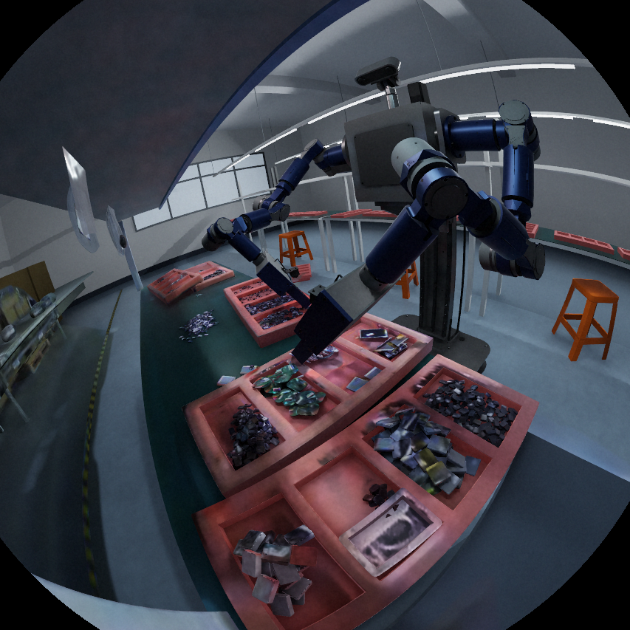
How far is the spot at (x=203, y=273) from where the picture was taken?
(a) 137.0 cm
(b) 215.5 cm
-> (a) 137.0 cm
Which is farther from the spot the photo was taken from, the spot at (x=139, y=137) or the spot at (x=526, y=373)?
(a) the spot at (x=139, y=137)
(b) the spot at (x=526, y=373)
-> (b) the spot at (x=526, y=373)
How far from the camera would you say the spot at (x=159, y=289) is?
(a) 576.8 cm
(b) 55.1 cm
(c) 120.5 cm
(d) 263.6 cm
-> (c) 120.5 cm
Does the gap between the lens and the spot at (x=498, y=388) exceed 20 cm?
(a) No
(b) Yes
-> (b) Yes
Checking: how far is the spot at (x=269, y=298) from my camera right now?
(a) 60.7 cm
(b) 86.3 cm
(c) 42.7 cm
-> (b) 86.3 cm
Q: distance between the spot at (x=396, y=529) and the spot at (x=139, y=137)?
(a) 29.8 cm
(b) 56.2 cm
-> (b) 56.2 cm
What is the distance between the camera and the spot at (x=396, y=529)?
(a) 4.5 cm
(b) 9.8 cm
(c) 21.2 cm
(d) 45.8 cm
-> (c) 21.2 cm
